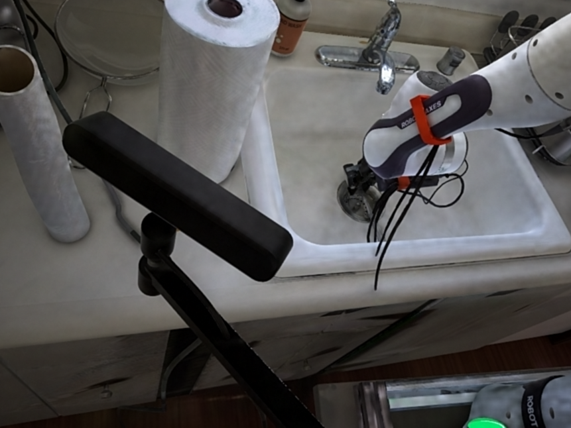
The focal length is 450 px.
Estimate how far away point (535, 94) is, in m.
0.539
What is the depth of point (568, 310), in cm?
122.5
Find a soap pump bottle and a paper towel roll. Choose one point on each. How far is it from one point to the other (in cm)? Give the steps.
Soap pump bottle: pixel (290, 27), depth ≈ 85.2 cm
Paper towel roll: pixel (207, 122), depth ≈ 58.5 cm
Offset across the image ≈ 23.2 cm
Depth offset = 85.2 - 58.5 = 26.7 cm
Total distance = √(offset across the image² + depth offset²) = √(23.2² + 26.7²) = 35.4 cm
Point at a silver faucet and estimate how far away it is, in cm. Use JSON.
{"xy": [329, 58], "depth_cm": 94.5}
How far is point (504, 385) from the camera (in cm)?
74.4
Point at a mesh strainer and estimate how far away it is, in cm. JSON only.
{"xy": [131, 29], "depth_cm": 82.0}
